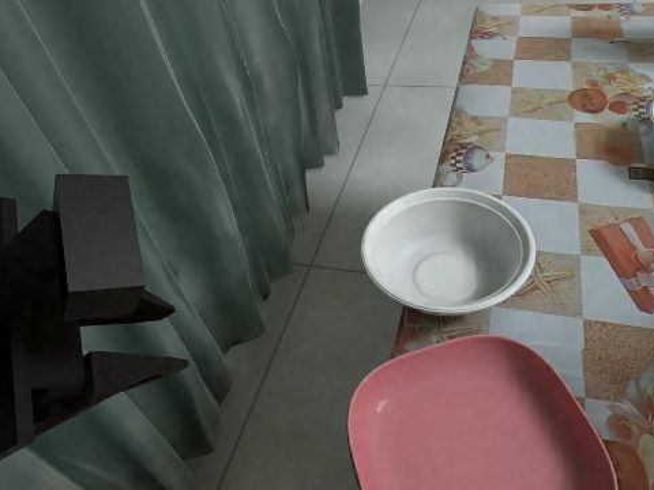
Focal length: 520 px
excess range of the point at (x=510, y=40) relative to the white bowl at (x=493, y=257)	27.4 centimeters.
nearer item, the point at (x=609, y=151) vs the point at (x=368, y=234)	The point at (x=368, y=234).
nearest pick (the point at (x=548, y=17), the point at (x=634, y=110))	The point at (x=634, y=110).
nearest pick (the point at (x=12, y=192), the point at (x=438, y=458))	The point at (x=438, y=458).
